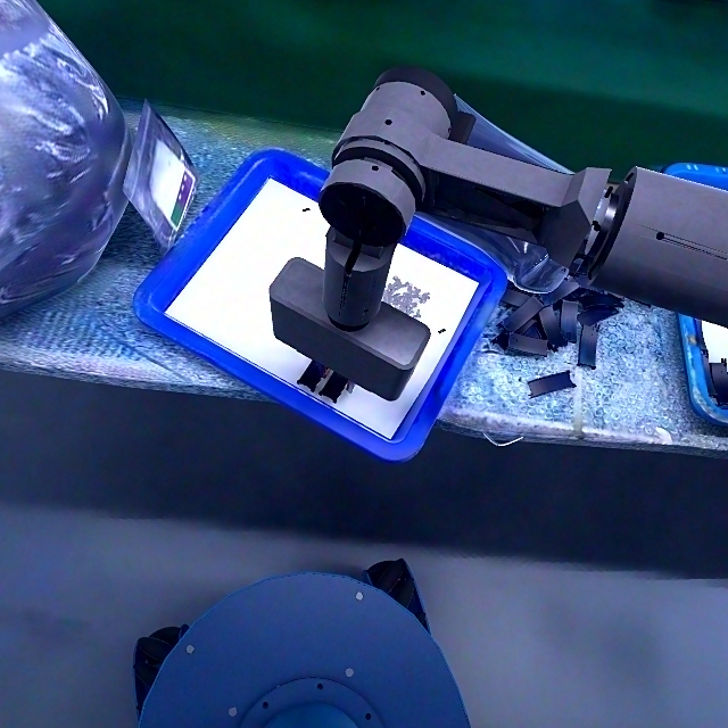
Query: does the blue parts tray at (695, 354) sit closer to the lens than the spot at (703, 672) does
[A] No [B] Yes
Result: [B] Yes
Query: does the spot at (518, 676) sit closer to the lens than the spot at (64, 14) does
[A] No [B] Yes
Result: [A] No
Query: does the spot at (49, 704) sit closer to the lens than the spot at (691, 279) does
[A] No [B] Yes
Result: [A] No
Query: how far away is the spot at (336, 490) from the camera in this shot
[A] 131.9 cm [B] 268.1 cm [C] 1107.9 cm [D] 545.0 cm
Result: [A] 131.9 cm
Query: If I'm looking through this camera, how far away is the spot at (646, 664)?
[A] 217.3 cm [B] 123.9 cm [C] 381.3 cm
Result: [B] 123.9 cm
